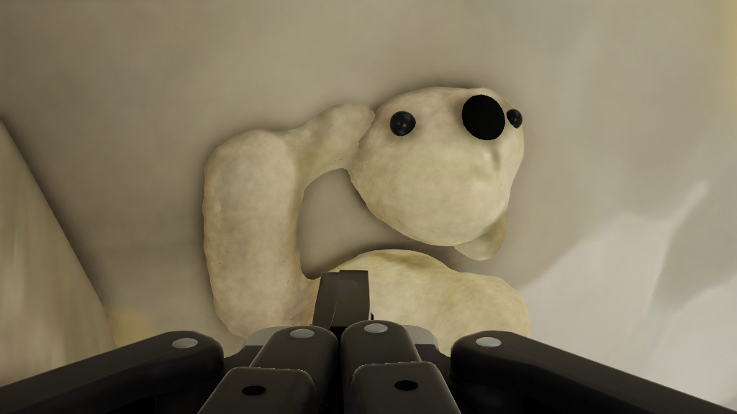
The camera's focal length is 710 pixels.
Now find how far the cream plush bear at x=451, y=173 is from the surface at x=181, y=187. Use centimetres. A rough figure will do. Answer in JSON. -> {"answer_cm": 8}
Now find how far the surface at x=473, y=231 is from the surface at x=622, y=107. Use centimetres. A rough figure will do. Answer in JSON. -> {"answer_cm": 9}
Now find how far the surface at x=410, y=233 is from the surface at x=373, y=72. Use centimetres. A rough figure will do. Answer in JSON. -> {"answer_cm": 5}
Now find how far the surface at x=621, y=262 is from the surface at x=206, y=321. Use centimetres. A rough figure will do. Answer in JSON. -> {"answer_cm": 18}
The surface at x=621, y=262 vs the surface at x=206, y=321: is the first one farther from the camera? Answer in JSON. -> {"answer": true}
How far does the cream plush bear at x=451, y=173 lie from the point of view of this shot, in centimetres? A rough figure will do. Answer in JSON. -> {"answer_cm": 21}
